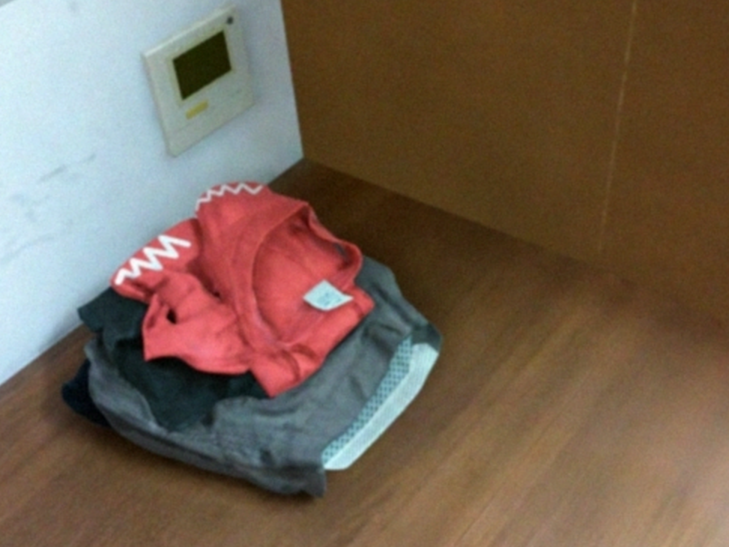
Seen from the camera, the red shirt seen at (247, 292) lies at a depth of 0.825 m.
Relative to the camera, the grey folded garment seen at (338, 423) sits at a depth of 0.794 m.
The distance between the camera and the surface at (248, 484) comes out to 0.807 m.
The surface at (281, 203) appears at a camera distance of 0.914 m.
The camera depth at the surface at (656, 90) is 0.808 m.
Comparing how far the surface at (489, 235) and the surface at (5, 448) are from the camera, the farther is the surface at (489, 235).
